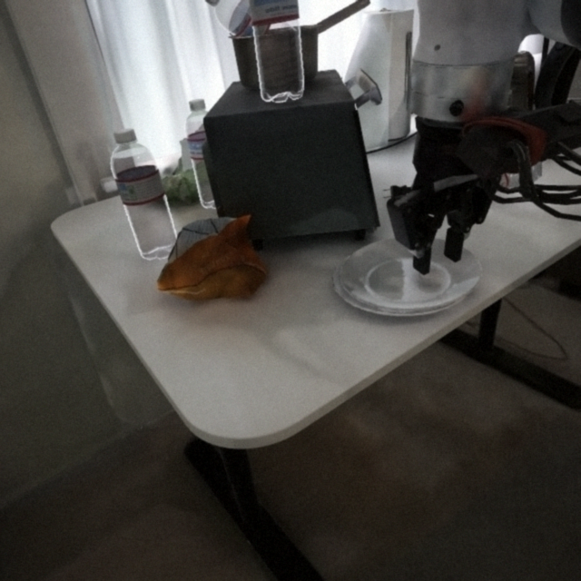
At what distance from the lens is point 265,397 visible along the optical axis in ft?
1.446

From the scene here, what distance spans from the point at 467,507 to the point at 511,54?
1.036 m

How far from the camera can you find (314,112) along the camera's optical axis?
585mm

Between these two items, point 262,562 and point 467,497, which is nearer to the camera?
point 262,562

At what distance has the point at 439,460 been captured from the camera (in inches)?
47.40

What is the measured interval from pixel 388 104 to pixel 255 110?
577 millimetres

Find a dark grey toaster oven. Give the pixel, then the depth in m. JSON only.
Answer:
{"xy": [252, 137], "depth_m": 0.603}

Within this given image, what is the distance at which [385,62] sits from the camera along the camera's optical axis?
102.0 centimetres

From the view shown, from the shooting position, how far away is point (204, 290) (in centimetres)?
59.0

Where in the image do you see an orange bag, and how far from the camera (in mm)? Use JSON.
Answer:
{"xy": [208, 267], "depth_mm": 594}

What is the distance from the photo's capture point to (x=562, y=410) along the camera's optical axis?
1.294 meters

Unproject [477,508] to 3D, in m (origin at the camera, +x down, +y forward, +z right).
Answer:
(0.521, 1.083, 0.447)

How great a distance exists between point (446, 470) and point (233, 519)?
0.554 m

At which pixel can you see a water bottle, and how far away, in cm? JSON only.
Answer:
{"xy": [136, 185], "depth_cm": 65.0}

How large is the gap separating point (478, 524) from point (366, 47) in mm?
1119

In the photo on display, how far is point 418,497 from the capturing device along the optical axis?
112.5 cm

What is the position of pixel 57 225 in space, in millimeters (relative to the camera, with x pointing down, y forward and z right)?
(-129, 904, -464)

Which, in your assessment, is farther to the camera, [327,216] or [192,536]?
[192,536]

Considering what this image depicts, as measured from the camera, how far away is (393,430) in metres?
1.303

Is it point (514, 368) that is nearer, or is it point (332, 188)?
point (332, 188)
